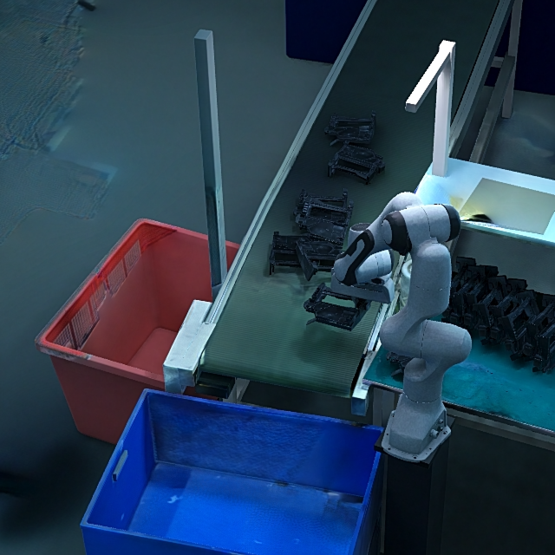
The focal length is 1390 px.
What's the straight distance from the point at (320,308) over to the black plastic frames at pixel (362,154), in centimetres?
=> 98
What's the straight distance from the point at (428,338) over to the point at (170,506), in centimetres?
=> 120
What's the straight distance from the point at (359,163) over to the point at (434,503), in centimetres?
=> 142
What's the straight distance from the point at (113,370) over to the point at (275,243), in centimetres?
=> 72
